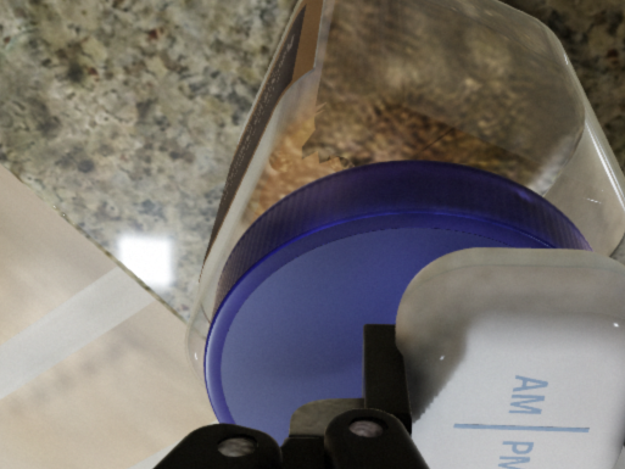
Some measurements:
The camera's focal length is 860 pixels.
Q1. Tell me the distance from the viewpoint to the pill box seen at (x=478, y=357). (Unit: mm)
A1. 143 millimeters

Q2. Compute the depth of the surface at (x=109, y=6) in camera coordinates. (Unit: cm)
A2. 35.8 centimeters

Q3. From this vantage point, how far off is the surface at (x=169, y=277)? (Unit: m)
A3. 0.438 meters

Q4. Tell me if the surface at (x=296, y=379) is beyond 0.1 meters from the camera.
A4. yep

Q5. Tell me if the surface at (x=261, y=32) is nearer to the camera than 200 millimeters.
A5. nope

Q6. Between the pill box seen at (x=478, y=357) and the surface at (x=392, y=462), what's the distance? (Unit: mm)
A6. 35 millimeters

